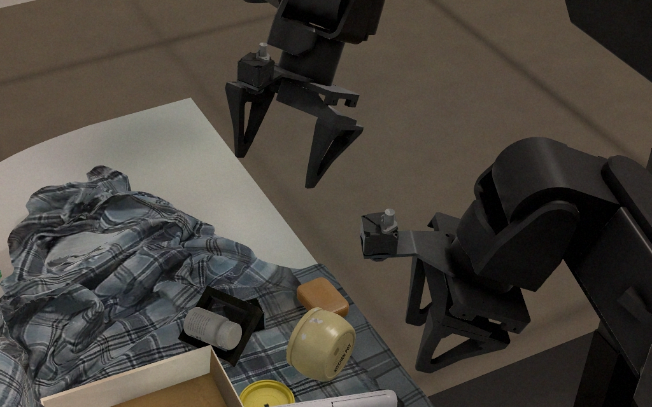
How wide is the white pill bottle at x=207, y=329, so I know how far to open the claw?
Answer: Around 32 millimetres.
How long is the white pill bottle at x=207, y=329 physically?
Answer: Around 65 millimetres.
